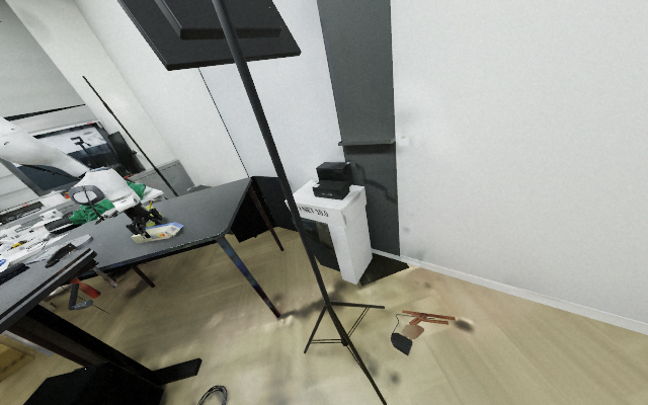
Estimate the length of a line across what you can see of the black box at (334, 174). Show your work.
Physical size: about 22.3 cm
Edge pixels: (317, 174), (352, 174)
Size in the image = 352 - 317 = 35 px
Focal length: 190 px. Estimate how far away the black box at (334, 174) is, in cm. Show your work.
Depth = focal length * physical size / size in the image = 190 * 22.3 / 35 = 121.1 cm
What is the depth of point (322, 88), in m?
1.04
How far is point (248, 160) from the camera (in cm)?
182.4
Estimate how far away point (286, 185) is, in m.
0.49
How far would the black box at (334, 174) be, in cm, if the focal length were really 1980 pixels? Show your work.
Depth = focal length * physical size / size in the image = 1980 * 22.3 / 35 = 1261.5 cm
